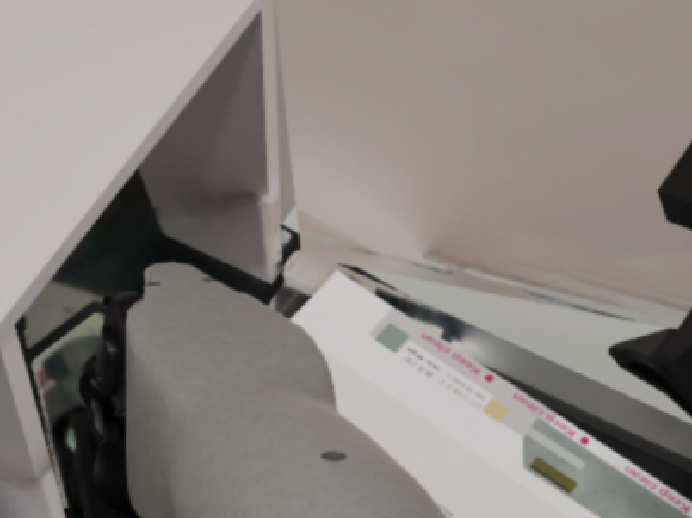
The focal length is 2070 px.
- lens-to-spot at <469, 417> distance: 1.3 m
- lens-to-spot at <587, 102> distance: 1.2 m
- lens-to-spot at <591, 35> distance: 1.2 m
